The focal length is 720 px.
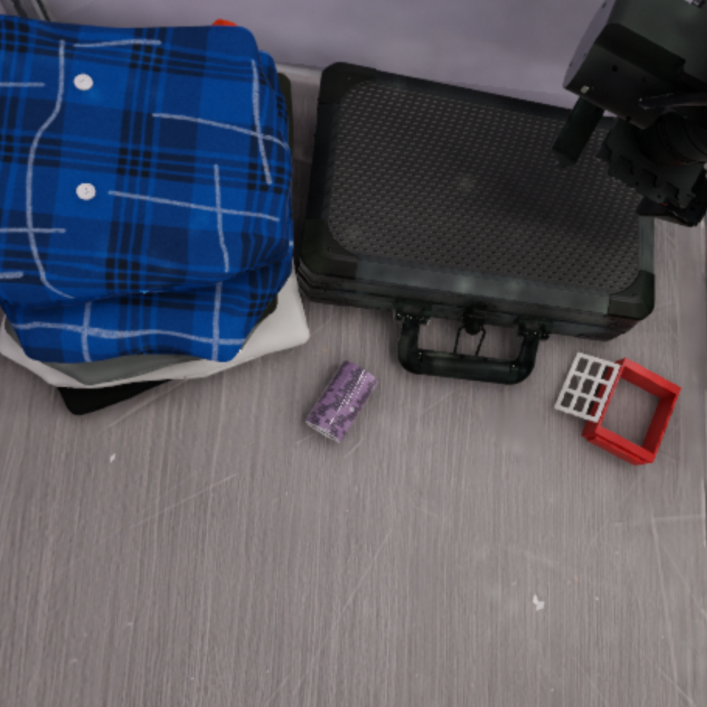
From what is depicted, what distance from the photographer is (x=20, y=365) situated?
0.691 m

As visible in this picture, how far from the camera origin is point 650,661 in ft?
2.205

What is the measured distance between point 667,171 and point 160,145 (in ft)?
1.243

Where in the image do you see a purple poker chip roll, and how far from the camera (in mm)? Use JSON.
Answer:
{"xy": [345, 404], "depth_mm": 665}

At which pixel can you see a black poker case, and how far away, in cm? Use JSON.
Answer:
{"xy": [415, 244], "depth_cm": 64.8}

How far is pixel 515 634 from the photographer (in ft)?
2.196

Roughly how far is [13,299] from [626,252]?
515mm

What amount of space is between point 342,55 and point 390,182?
0.737 feet

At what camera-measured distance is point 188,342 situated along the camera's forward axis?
0.589m

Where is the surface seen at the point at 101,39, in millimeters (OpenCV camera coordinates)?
(-183, -238, 588)

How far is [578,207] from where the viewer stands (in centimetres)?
66.9

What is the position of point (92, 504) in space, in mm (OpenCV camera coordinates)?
(-219, 132, 670)

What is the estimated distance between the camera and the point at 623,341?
2.432 ft

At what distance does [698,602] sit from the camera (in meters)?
0.688

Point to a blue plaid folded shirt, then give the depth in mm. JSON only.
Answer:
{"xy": [198, 135], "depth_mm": 573}

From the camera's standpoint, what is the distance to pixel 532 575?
2.238 ft
